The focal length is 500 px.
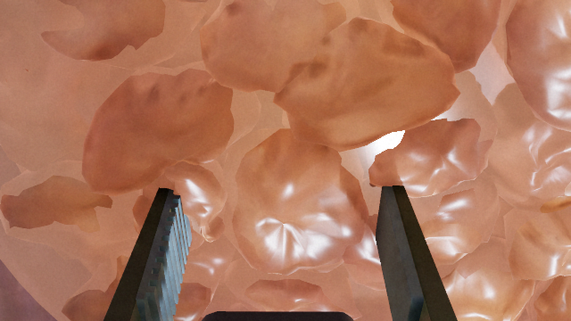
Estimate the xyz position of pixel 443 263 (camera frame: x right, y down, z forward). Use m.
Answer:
(0.057, 0.037, 0.179)

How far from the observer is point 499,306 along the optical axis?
18.6 cm

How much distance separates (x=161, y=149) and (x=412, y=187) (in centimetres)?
7.7

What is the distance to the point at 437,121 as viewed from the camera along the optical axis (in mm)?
151

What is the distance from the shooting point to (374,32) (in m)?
0.123

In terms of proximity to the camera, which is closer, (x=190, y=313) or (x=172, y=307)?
(x=172, y=307)

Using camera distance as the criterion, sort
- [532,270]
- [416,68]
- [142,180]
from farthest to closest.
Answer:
[532,270]
[142,180]
[416,68]

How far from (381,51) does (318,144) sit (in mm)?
39

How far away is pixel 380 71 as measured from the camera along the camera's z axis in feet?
0.416

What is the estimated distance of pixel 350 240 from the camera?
16.8 cm

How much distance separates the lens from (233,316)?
7.4cm

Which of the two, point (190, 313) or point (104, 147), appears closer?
point (104, 147)

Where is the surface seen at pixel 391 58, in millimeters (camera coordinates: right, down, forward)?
(26, -25, 124)

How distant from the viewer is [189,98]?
0.135 meters

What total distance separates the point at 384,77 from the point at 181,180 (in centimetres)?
6.6

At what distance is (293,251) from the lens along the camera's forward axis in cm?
16.9
